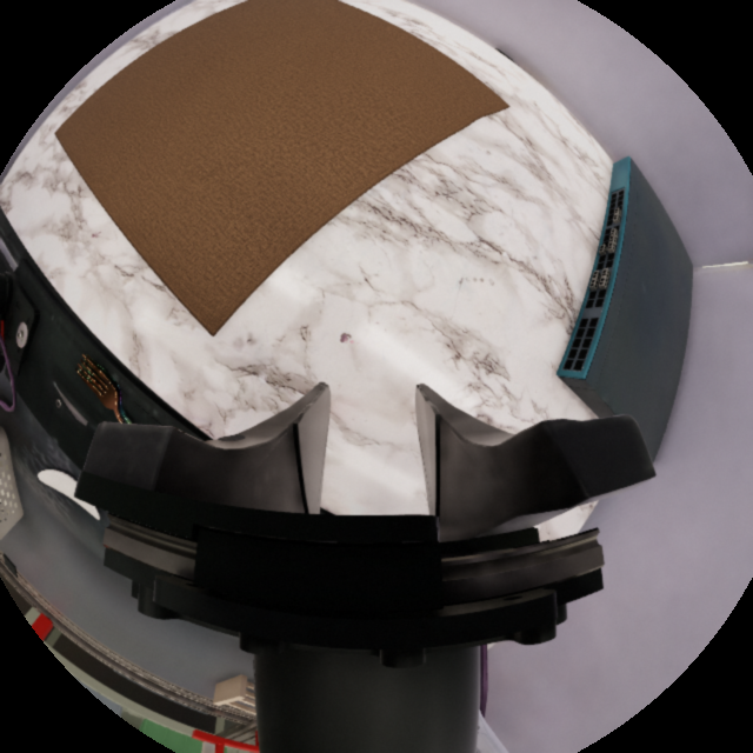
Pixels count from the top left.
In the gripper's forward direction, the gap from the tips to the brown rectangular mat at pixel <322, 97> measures 28.5 cm.
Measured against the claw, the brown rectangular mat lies left.
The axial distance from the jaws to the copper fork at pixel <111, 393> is 2.2 cm.
